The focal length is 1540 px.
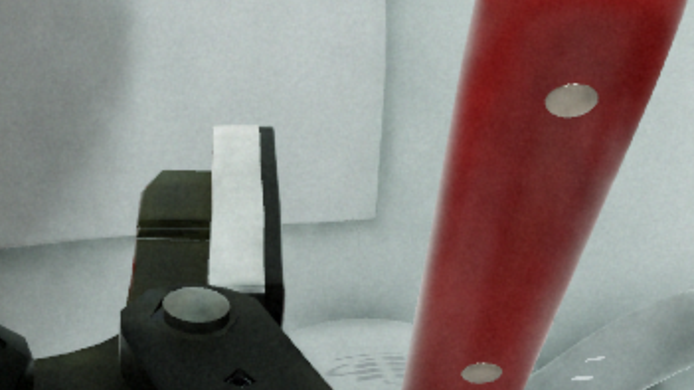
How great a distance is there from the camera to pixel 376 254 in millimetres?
303

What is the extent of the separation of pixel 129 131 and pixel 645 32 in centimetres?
17.6

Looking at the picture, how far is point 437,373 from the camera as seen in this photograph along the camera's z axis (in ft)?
0.580

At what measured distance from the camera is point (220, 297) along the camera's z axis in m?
0.120

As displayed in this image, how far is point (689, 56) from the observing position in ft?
1.002

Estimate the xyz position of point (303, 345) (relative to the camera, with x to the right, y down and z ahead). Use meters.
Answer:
(-0.008, 0.028, 0.283)

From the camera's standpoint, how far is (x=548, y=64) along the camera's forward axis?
13.1cm

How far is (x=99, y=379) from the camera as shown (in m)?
0.120

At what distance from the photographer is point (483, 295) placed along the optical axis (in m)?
0.162

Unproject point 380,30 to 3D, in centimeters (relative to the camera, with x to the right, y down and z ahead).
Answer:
(0.6, -3.1, 29.5)

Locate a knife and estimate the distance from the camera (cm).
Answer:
[524, 208], 14.9 cm

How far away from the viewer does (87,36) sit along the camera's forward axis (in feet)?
0.951
